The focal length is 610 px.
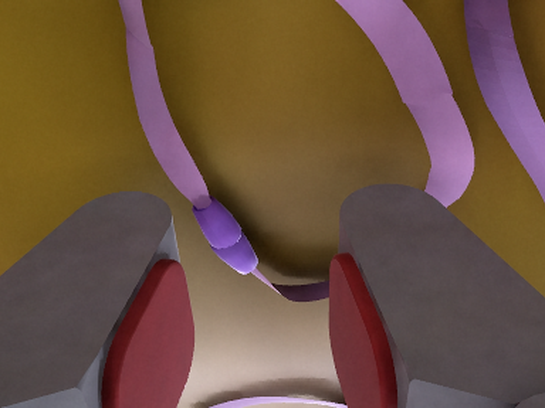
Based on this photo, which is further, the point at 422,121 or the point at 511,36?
the point at 422,121

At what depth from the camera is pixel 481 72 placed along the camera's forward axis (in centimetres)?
11.3

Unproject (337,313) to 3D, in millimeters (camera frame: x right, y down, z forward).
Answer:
(12, 20, 112)

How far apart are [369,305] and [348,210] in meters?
0.02

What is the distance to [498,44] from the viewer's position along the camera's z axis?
10.4 centimetres

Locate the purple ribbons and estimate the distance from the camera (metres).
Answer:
(403, 36), 0.107 metres

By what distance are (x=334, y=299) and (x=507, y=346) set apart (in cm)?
3.5

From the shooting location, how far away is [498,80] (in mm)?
112

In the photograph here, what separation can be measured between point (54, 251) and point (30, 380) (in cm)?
2.7

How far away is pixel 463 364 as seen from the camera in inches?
3.27

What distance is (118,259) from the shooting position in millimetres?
103

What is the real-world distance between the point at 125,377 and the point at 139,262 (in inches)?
0.76

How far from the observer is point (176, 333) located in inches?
4.41

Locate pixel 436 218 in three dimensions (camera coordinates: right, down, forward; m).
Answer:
(0.029, 0.003, 0.108)

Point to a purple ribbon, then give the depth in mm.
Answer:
(508, 109), 118 mm

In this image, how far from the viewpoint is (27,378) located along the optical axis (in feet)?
0.28

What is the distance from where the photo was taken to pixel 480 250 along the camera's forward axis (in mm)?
101

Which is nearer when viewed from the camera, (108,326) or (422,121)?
(108,326)
